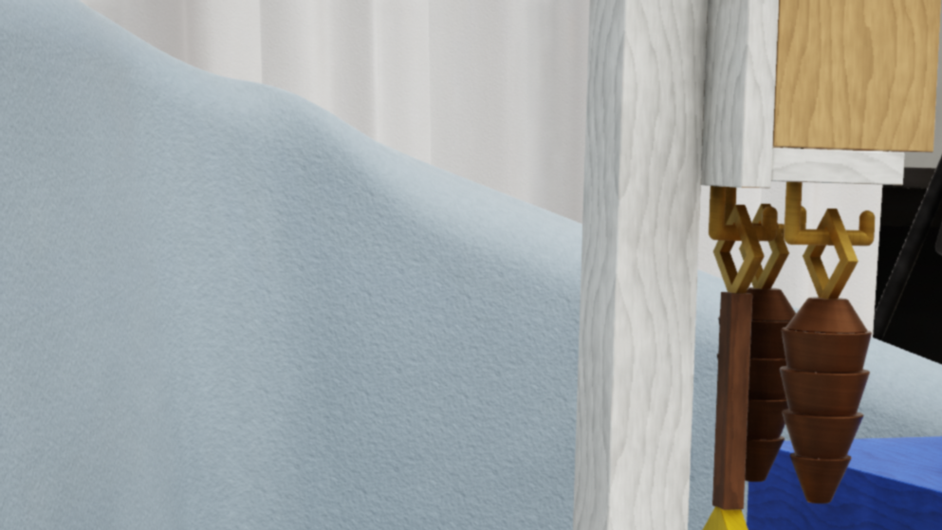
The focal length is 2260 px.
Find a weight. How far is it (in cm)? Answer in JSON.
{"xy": [835, 394], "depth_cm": 56.3}
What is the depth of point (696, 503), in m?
0.919
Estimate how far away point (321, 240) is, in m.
0.907
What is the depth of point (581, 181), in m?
1.475
